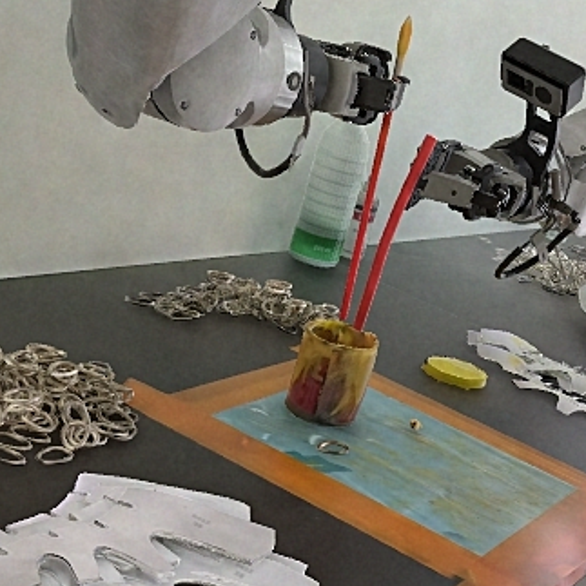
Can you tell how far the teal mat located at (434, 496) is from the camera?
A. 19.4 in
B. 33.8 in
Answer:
B
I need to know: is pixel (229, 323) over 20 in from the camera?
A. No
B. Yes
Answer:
B
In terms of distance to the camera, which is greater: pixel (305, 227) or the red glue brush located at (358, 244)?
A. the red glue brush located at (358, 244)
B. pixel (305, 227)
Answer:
B
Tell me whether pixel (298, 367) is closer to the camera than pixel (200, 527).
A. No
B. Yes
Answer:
A
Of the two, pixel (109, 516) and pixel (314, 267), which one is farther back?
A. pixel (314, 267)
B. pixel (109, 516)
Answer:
A
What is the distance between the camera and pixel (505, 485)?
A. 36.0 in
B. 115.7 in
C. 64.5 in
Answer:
A
